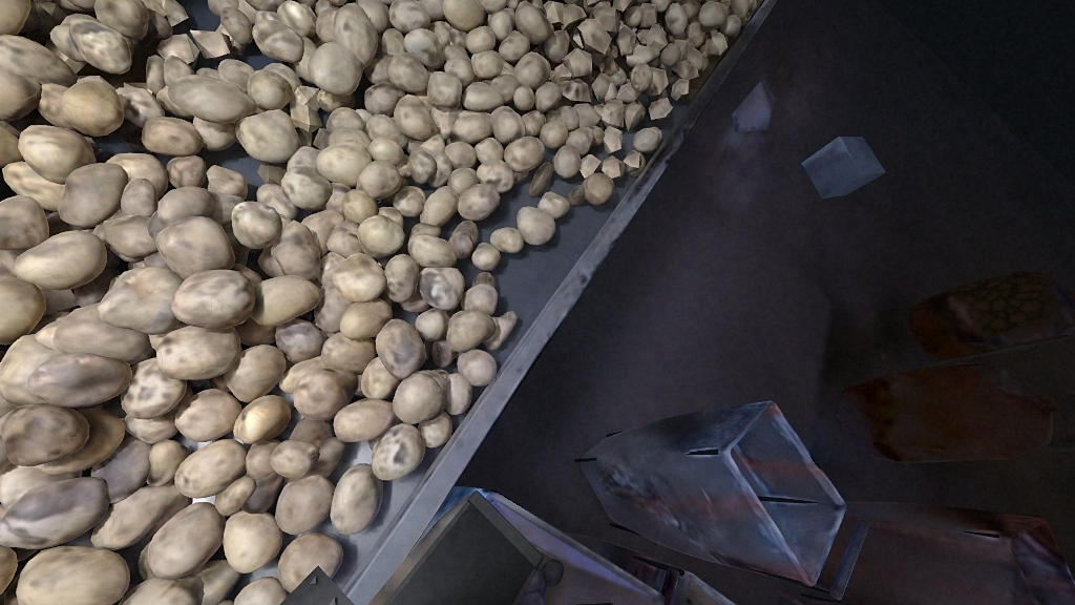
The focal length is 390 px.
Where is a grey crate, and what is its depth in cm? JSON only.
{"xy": [744, 502], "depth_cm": 71.7}
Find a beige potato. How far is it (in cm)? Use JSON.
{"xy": [199, 237], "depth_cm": 33.3}
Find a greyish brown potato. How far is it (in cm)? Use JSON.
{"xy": [65, 383], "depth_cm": 28.7}
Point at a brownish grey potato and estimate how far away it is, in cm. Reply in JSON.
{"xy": [48, 430], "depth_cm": 27.7}
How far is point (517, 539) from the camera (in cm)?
18.0
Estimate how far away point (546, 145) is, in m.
0.629
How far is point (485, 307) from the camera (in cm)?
47.6
